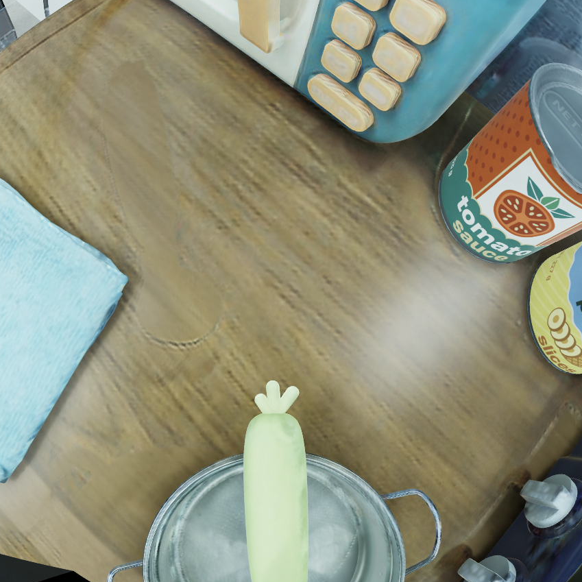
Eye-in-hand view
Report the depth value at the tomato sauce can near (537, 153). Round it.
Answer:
About 14 cm
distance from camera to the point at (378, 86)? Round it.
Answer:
About 18 cm
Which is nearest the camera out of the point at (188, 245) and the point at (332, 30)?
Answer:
The point at (332, 30)
